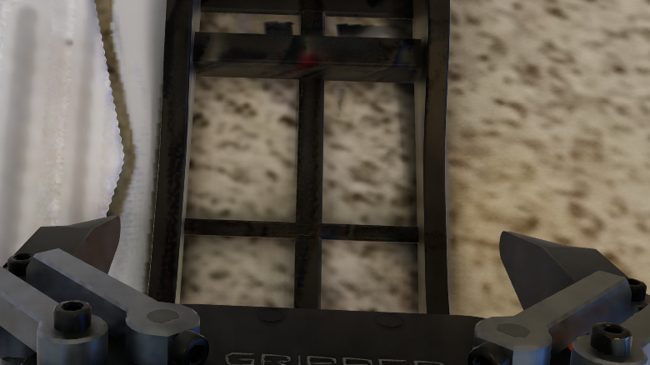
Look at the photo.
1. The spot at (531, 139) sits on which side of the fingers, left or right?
The spot at (531, 139)? right.
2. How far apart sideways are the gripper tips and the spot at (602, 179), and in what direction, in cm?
My estimate is 9.4 cm to the right.
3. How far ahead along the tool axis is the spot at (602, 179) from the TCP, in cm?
Roughly 3.1 cm ahead of the tips.
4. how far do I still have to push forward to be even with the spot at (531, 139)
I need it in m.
Around 0.037 m to go.
